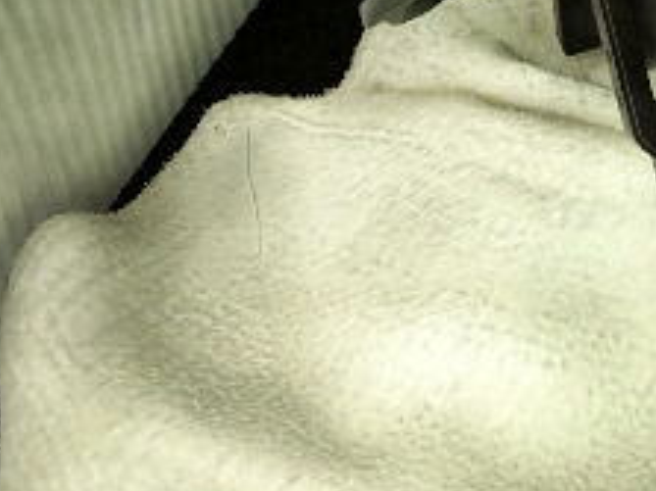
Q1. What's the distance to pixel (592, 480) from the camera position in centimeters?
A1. 40.1

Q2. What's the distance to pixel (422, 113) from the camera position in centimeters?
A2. 44.5

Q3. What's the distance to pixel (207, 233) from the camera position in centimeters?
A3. 44.8

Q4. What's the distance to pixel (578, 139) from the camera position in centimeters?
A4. 42.5

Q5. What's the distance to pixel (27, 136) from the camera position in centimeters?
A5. 42.0

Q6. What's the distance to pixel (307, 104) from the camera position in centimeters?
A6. 46.7

